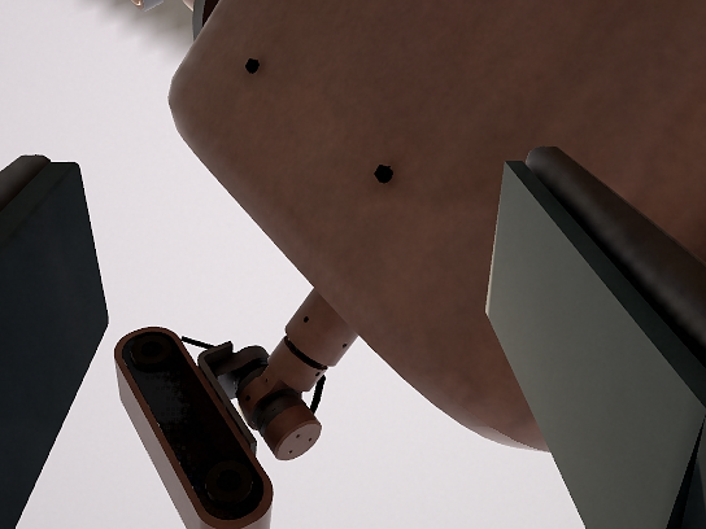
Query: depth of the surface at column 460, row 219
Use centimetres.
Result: Approximately 24.7 centimetres.
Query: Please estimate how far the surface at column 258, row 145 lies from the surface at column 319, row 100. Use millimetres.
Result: Approximately 39 millimetres.
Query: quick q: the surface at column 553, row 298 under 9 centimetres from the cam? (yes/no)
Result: Yes.
